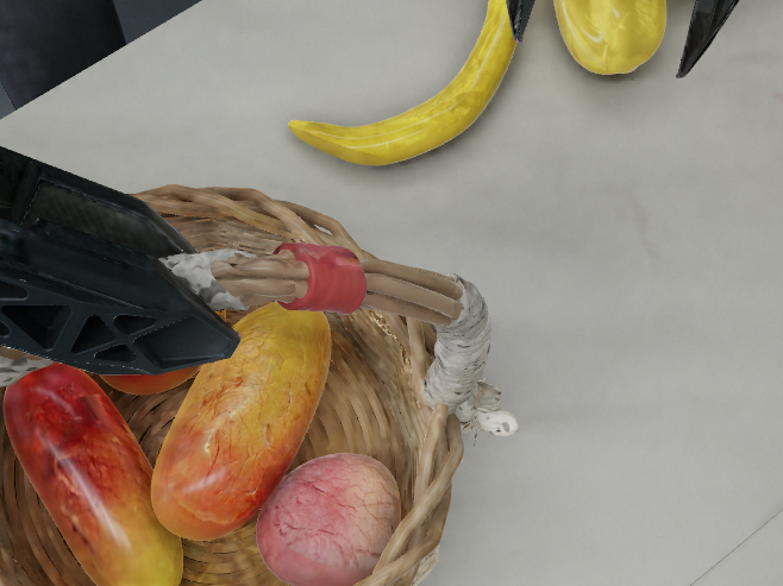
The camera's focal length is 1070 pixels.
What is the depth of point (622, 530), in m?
0.512
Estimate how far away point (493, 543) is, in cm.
50.8
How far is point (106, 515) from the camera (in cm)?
42.7
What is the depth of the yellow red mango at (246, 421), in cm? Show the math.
Real span ≈ 5.1 cm
Opposite edges: (188, 392), (298, 448)
Span in pixels = √((298 - 188)² + (448 - 392)²) = 123 px
Depth = focal length × real span / span in pixels = 1070 × 5.1 / 123 = 44.4 cm
